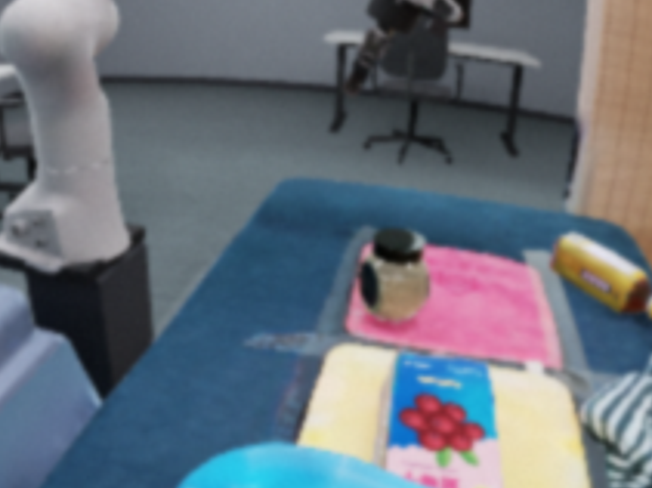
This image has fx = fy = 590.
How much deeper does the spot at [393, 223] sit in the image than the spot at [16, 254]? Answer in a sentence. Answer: In this image, the spot at [393, 223] is behind the spot at [16, 254] by roughly 250 mm.
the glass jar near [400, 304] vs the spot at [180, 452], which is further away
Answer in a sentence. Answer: Of the two, the glass jar near [400, 304] and the spot at [180, 452], the farther is the glass jar near [400, 304].
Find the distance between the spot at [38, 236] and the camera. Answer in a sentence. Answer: Looking through the camera, the spot at [38, 236] is about 783 mm away.
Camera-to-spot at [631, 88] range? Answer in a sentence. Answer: Relative to the camera, the spot at [631, 88] sits at a depth of 1109 mm.
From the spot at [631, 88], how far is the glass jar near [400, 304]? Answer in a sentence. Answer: As the crow flies, the spot at [631, 88] to the glass jar near [400, 304] is 796 mm.
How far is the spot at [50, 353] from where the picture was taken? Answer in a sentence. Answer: From the viewpoint of this photo, the spot at [50, 353] is 711 mm away.
